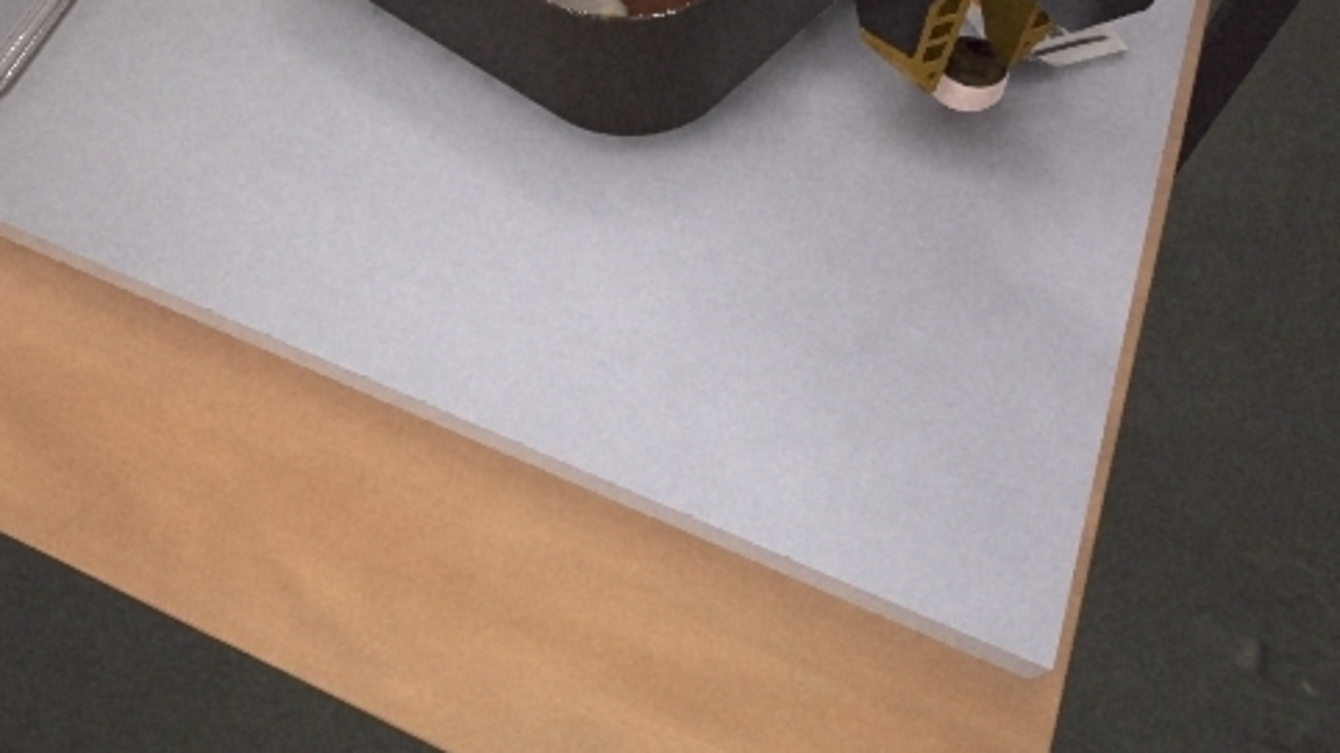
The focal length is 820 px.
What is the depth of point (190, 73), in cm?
38.7
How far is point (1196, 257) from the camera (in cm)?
113.0
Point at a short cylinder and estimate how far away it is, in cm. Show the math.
Position in the image: (971, 90)
Opposite edges: (959, 110), (990, 42)
Span in the image = sqrt((990 - 959)**2 + (110 - 42)**2) = 75 px
Physical span ~ 3.6 cm
Distance from the camera = focal length * physical span / span in the image = 820 * 3.6 / 75 = 39.4 cm
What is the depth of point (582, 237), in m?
0.347
